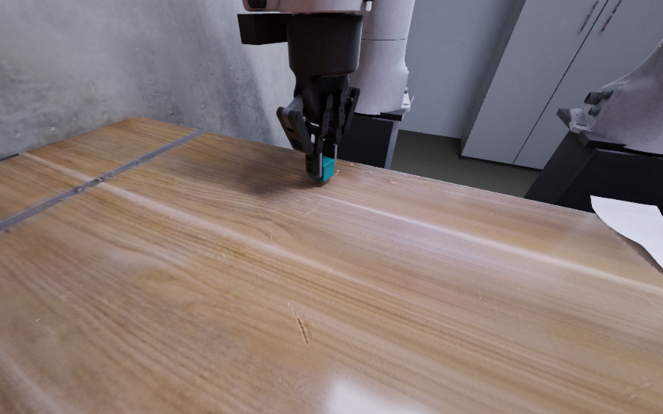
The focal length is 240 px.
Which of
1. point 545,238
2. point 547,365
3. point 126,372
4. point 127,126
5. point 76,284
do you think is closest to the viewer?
point 126,372

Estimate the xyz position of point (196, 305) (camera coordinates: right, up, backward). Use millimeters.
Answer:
(-117, -85, -198)

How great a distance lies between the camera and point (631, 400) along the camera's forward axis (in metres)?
0.17

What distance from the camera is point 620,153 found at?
471mm

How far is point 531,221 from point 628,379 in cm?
16.7

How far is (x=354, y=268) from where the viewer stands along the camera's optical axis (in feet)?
0.78

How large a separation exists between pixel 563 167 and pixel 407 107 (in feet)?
1.15

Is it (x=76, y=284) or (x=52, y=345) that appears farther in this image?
(x=76, y=284)

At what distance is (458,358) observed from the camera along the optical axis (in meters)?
0.18

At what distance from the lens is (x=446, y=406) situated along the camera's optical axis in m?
0.16

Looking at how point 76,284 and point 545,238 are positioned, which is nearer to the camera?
point 76,284

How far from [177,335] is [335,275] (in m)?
0.14

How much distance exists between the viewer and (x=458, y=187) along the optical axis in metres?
0.36

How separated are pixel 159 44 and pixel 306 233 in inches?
25.80

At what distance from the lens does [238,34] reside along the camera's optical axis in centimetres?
79.5

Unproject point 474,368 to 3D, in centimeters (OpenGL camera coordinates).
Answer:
(10.0, -11.5, -17.6)

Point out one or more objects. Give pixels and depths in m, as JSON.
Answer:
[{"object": "white paper strip", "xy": [646, 232], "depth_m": 0.300}]

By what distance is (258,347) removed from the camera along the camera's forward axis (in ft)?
0.57
